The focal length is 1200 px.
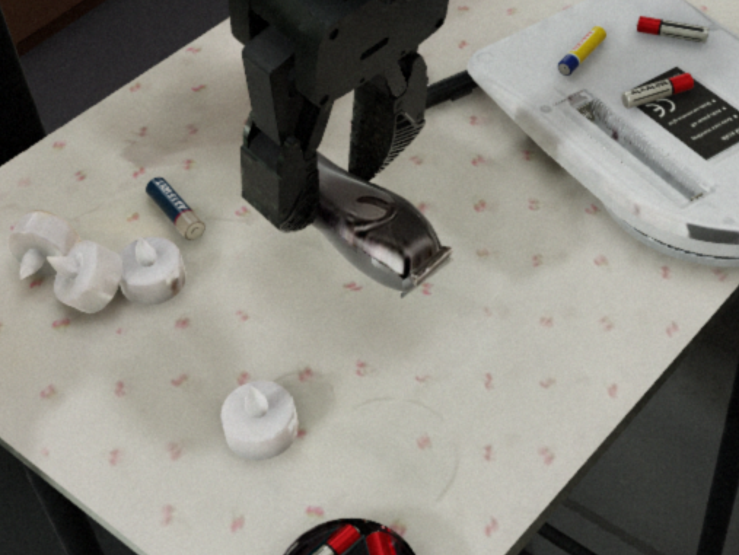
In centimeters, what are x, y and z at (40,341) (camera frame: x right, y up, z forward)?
(-18.0, -3.5, 65.9)

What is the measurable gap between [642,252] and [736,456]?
0.51m

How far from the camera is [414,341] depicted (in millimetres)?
640

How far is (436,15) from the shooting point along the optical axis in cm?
51.7

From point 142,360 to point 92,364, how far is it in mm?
27

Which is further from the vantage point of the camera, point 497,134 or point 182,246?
point 497,134

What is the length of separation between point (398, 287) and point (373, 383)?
2.50 inches

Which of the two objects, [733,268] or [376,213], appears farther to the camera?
[733,268]

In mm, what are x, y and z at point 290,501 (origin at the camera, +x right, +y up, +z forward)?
(-38, -108, 580)

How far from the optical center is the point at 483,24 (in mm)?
823

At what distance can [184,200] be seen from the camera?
72.6 centimetres

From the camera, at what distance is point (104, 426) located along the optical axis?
24.34 inches

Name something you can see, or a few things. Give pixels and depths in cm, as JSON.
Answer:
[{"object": "grey hair clipper", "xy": [388, 243], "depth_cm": 58.0}, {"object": "tipped white tea light", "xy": [47, 230], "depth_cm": 66.9}]

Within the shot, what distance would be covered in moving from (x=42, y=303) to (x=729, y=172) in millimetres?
391

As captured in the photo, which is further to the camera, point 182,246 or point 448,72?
point 448,72

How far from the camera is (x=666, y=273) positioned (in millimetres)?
658

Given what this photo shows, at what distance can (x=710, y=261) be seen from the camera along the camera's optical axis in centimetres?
65.6

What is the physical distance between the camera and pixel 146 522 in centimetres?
58.1
